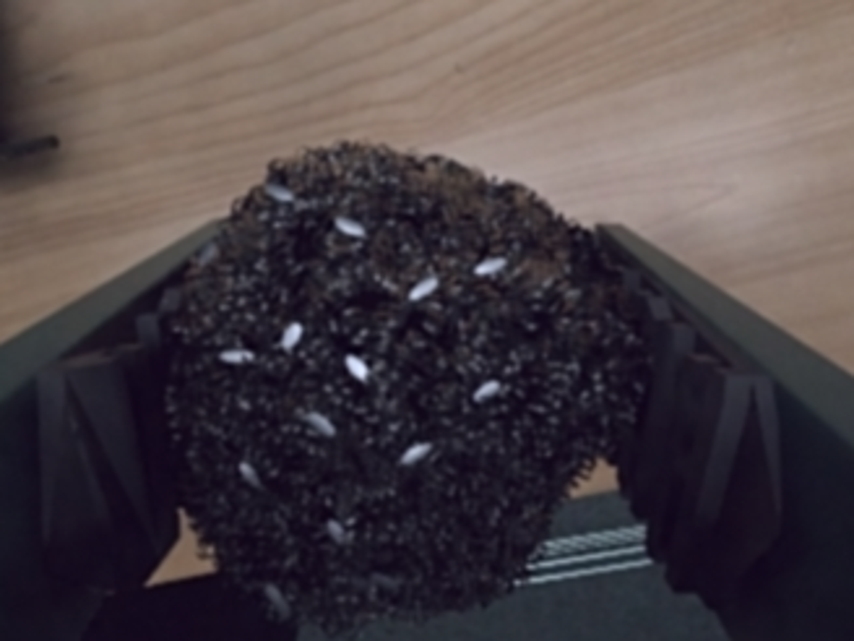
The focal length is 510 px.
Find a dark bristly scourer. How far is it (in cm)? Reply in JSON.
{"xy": [410, 449], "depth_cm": 4.1}
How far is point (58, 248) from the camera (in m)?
0.214
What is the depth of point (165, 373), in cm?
5.0
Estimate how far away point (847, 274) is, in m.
0.208
